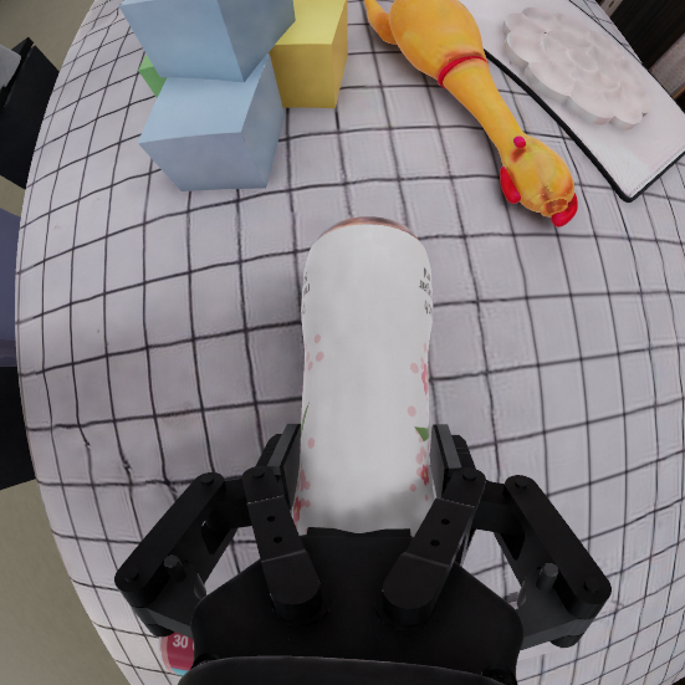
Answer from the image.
(1) How much space is there between your fingertips and the orange rubber chicken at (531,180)?
Solution: 201 millimetres
(2) Operator check: the white paint palette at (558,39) left or right of TCP?
Solution: right
(3) How far left or right should I steer the arm to line up with the blue cube at (168,25)?
Solution: 109 millimetres left
